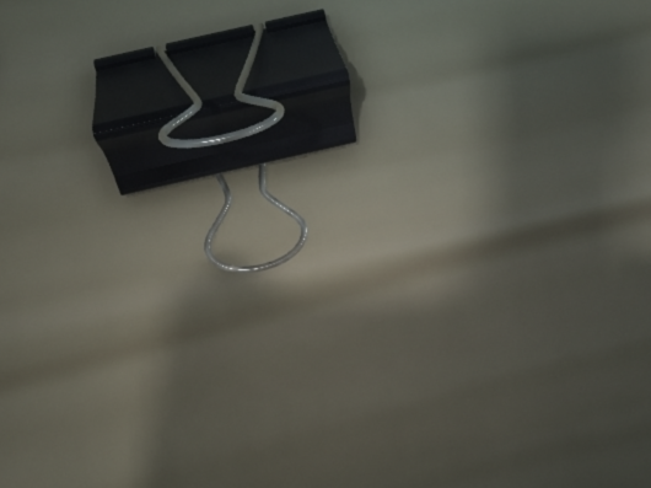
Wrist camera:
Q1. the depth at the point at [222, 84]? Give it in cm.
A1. The scene depth at the point at [222, 84] is 17.6 cm.

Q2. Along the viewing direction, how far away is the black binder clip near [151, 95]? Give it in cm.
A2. From the viewpoint of this photo, the black binder clip near [151, 95] is 17.7 cm away.

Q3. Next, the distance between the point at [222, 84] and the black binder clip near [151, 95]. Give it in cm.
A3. The estimated distance from the black binder clip near [151, 95] to the point at [222, 84] is 1.4 cm.

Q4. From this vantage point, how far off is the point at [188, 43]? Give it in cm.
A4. The z-distance from the camera to the point at [188, 43] is 18.9 cm.

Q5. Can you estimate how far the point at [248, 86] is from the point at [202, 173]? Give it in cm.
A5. A string stretched from the point at [202, 173] to the point at [248, 86] would measure 2.2 cm.

